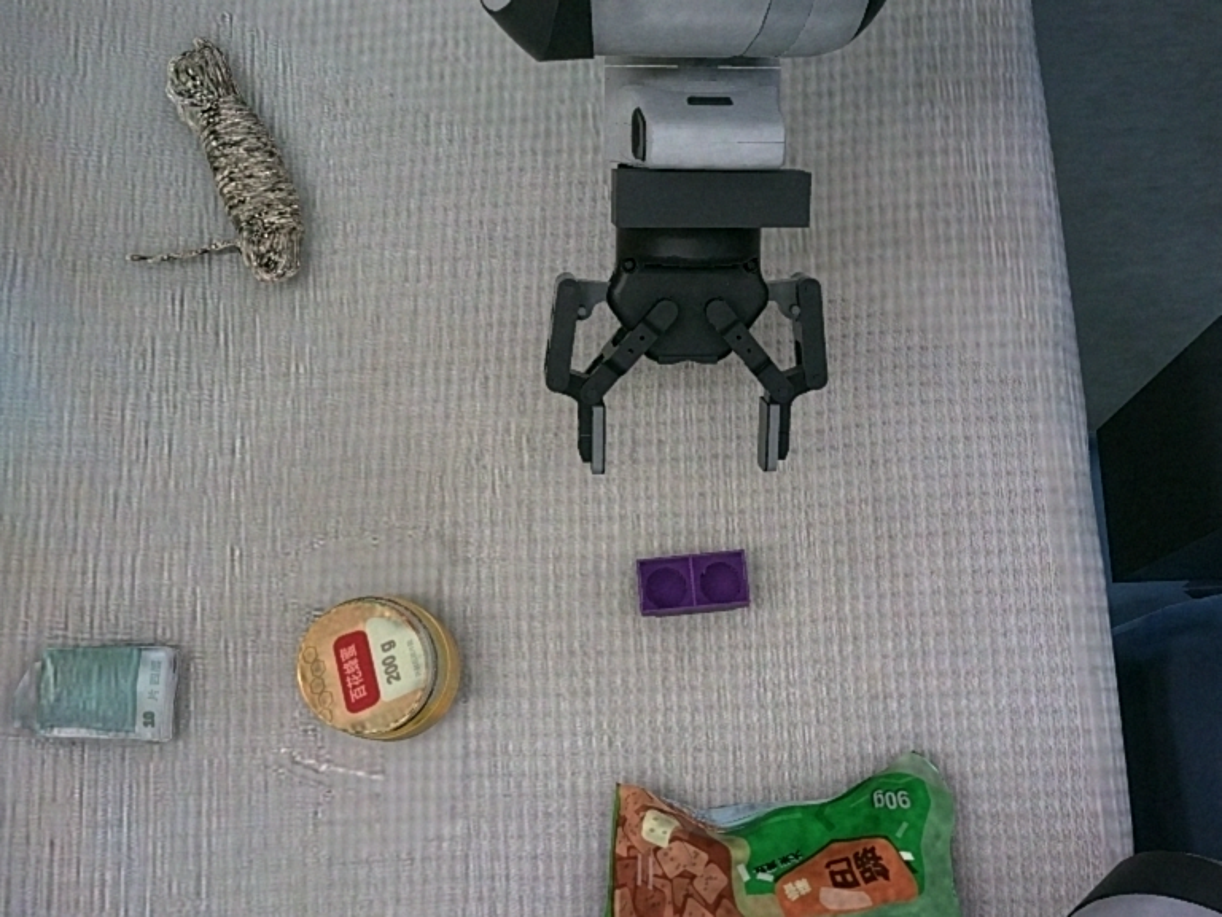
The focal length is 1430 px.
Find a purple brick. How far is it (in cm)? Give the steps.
Location: (694, 573)
Edges: (638, 589), (747, 578)
Apparent size = √((747 − 638)² + (589 − 578)²) = 110 px
Physical size ≈ 6.4 cm
Distance from the camera = focal length × physical size / apparent size = 1430 × 6.4 / 110 = 83.2 cm
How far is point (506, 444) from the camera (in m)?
0.889
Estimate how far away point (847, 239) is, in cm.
90.1
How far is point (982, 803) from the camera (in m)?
0.817
